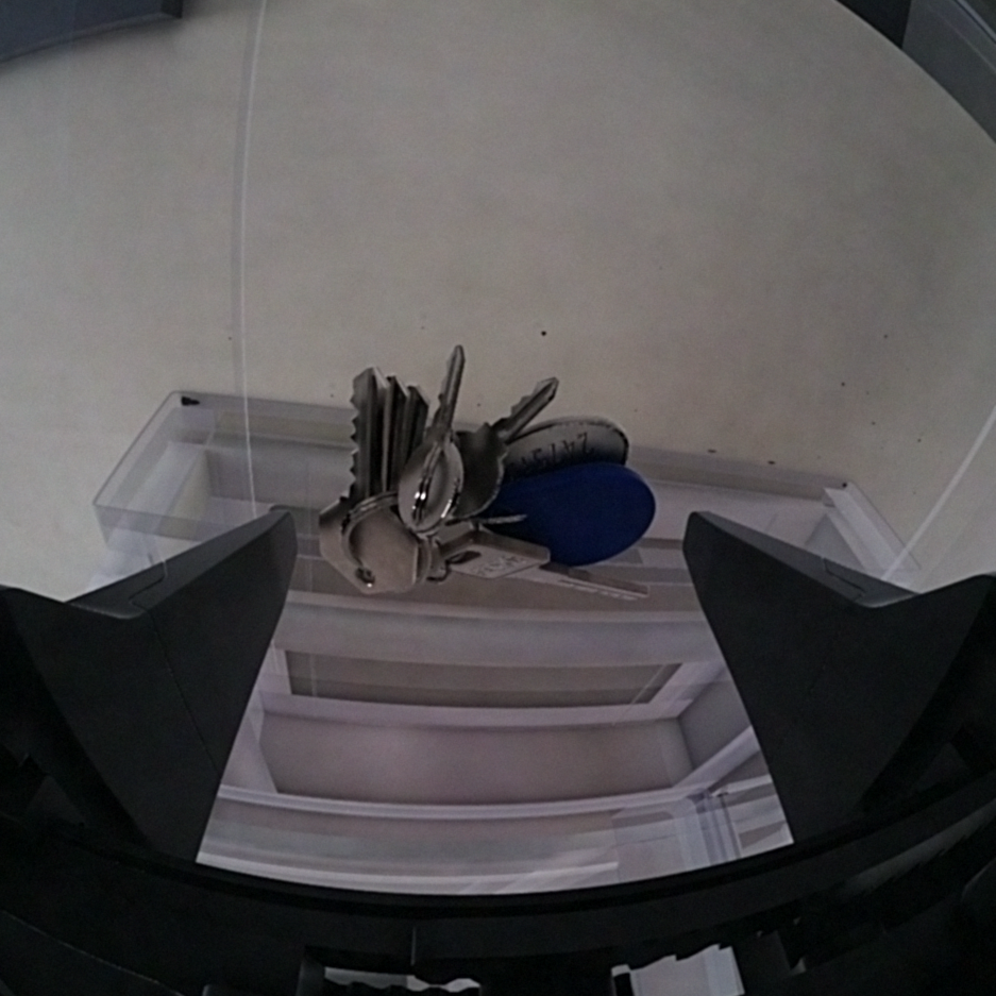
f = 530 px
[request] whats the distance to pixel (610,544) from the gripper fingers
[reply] Around 2.9 centimeters, I'd say.
